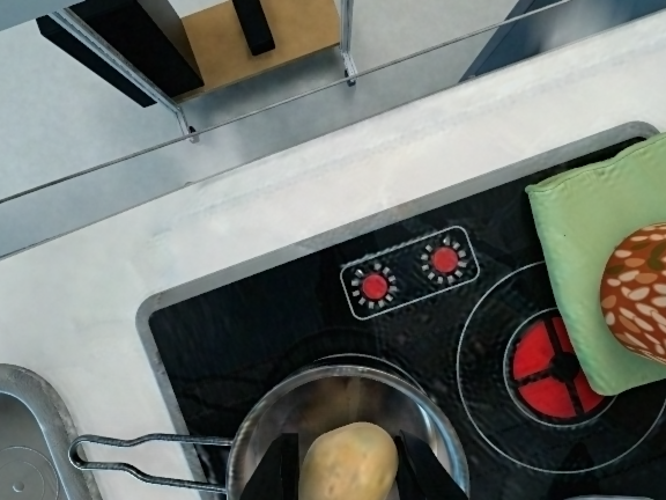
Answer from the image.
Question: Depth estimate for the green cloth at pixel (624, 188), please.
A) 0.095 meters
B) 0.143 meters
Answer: B

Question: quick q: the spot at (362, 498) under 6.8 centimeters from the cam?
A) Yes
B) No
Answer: B

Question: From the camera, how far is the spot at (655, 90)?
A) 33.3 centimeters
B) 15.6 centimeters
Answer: B

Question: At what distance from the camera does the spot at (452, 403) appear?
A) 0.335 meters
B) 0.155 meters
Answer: B

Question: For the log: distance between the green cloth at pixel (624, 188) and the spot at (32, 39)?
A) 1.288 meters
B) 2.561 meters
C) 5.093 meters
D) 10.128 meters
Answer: A

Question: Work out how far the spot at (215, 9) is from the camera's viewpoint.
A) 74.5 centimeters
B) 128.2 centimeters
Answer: A

